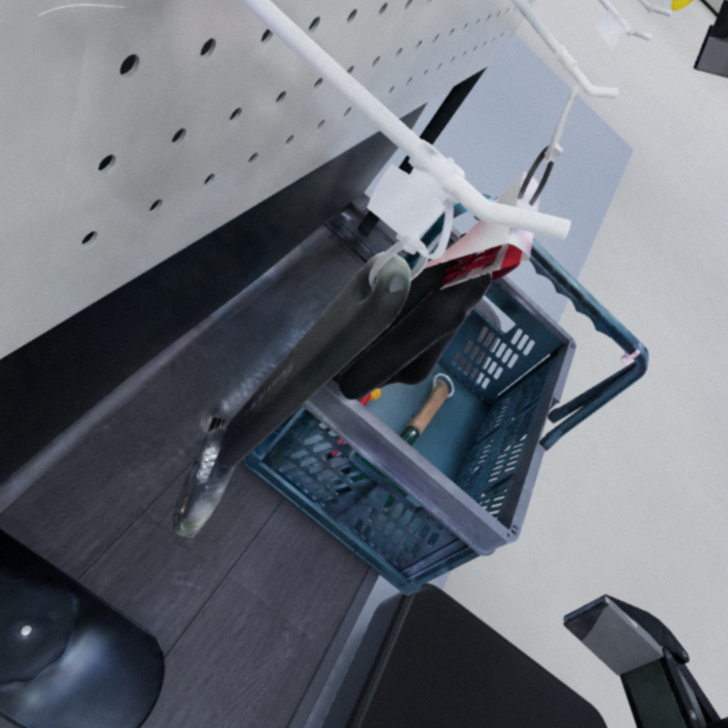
Tell me the distance from the camera to the point at (105,437). Answer: In this image, the depth of the point at (105,437) is roughly 464 millimeters.
Of the point at (191,407) and the adjustable wrench located at (363,318), which is a longer way from the camera? Answer: Depth comparison of the point at (191,407) and the adjustable wrench located at (363,318): the farther is the point at (191,407).
Tell me the distance from the viewpoint to the hand trowel located at (439,391). Answer: Relative to the camera, the hand trowel located at (439,391) sits at a depth of 655 millimeters.
How far does the blue basket located at (415,558) sit from the adjustable wrench located at (363,318)? Answer: The real-world distance between the adjustable wrench located at (363,318) and the blue basket located at (415,558) is approximately 394 millimeters.
